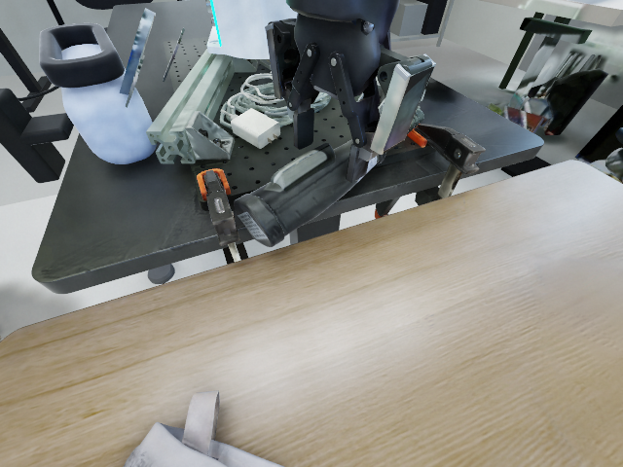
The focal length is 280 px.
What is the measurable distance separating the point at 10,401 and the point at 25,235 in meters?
1.450

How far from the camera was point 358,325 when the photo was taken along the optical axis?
0.212 meters

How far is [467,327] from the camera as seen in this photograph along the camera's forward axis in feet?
0.694

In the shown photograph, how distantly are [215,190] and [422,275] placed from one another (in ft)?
0.640

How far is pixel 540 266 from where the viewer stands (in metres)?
0.250

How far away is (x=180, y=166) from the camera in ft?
1.101

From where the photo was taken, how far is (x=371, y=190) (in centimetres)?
30.7

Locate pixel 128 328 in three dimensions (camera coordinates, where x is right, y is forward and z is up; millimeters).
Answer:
(-138, 208, -72)

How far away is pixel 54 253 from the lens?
248mm

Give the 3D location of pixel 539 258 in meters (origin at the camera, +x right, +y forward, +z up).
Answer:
(0.212, 0.256, -0.023)

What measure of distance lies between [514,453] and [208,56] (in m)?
0.582

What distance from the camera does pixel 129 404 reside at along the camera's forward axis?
176 millimetres

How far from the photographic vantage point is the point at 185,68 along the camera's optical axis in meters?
0.523

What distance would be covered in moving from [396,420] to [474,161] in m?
0.261

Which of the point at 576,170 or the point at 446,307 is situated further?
the point at 576,170

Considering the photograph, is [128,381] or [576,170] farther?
[576,170]

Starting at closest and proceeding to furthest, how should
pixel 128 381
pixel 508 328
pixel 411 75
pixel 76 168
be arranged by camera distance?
pixel 411 75, pixel 128 381, pixel 508 328, pixel 76 168

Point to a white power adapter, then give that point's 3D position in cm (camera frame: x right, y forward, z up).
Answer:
(252,129), at (-7.0, 32.9, 12.4)
